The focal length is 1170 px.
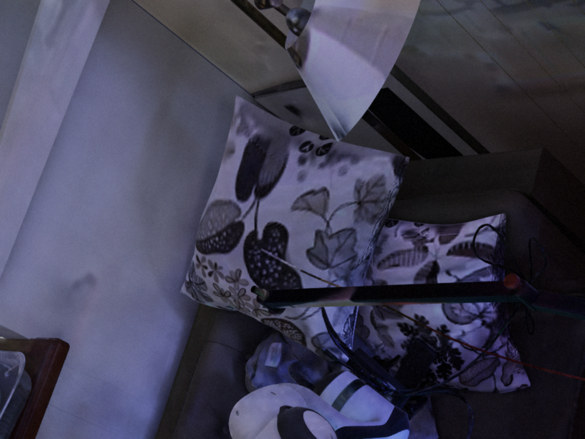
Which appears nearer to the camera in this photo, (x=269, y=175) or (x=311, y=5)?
(x=311, y=5)

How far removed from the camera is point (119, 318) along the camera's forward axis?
248.0 centimetres

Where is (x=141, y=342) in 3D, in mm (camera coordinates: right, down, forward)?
(-326, 266, 2519)

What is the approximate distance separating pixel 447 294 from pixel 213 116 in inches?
44.24

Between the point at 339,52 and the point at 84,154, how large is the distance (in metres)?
0.731

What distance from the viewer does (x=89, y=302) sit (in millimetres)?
2426

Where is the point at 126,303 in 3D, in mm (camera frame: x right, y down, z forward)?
(-355, 180, 2495)

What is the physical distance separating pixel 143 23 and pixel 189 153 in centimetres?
30.8

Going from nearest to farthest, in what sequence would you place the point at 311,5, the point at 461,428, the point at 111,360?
the point at 311,5
the point at 461,428
the point at 111,360

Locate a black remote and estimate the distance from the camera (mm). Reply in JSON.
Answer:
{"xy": [416, 362], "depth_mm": 2321}

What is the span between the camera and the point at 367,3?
1950 millimetres

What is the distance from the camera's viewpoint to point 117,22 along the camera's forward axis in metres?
2.519

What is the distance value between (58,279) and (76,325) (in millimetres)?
105

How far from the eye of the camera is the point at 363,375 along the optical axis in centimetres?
215.9

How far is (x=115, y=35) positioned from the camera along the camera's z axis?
251.3cm

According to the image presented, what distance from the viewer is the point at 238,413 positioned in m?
1.784

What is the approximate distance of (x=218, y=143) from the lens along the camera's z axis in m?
2.714
